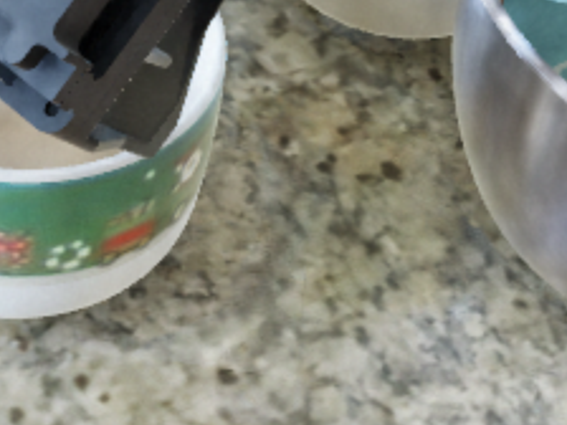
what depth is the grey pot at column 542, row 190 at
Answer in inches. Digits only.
17.7
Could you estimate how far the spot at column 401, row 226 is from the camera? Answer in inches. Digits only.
21.2
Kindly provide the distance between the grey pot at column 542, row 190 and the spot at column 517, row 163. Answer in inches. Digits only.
0.5
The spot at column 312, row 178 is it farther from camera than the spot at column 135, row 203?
yes
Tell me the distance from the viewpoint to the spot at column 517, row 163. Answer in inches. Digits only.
17.8
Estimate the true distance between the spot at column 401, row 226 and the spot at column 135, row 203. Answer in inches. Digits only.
5.3
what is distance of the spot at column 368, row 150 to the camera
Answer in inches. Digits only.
22.1
